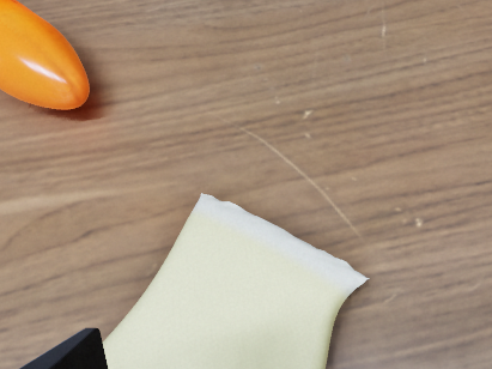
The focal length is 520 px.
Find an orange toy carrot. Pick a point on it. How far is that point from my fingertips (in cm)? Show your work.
Where the fingertips would meet: pixel (308, 348), depth ~ 11.3 cm
Orange toy carrot: pixel (44, 71), depth ~ 22.3 cm
Ahead = object depth - fingertip depth = 22.3 - 11.3 = 11.0 cm
Right of the fingertips ~ -11.1 cm
Down from the fingertips ~ -8.2 cm
Straight-line distance = sqrt(ahead**2 + right**2 + down**2) = sqrt(11.0**2 + (-11.1)**2 + (-8.2)**2) = 17.6 cm
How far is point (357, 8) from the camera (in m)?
0.282
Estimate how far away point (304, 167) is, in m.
0.237
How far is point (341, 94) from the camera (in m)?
0.256
